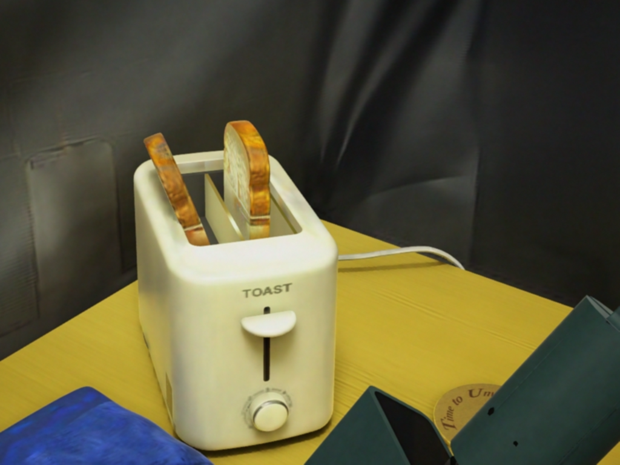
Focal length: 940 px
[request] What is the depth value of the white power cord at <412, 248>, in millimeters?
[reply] Approx. 959 mm.
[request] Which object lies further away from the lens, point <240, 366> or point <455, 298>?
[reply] Point <455, 298>.
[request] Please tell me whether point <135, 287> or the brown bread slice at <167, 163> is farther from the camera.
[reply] Point <135, 287>.
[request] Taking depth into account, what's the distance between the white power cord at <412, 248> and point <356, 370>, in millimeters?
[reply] Approx. 180 mm.
